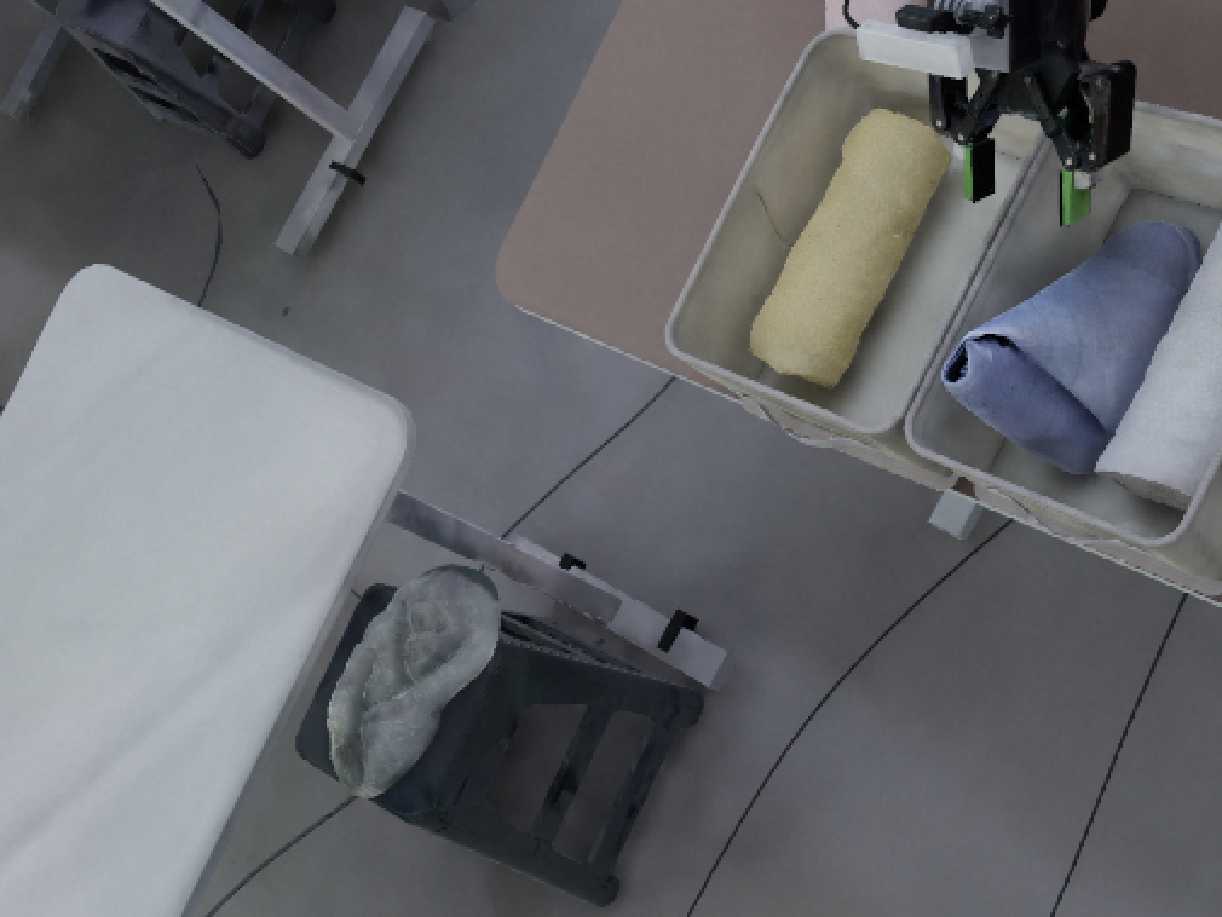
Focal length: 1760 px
Prompt: I'm wondering whether the yellow rolled towel at (896, 175) is less wide than 0.18 meters.
Response: yes

Prompt: which is bigger between the yellow rolled towel at (896, 175) and the crumpled bag at (398, 685)
Response: the crumpled bag

Prompt: Nearer to camera: the dark stool at (538, 678), or the yellow rolled towel at (896, 175)?
Response: the yellow rolled towel

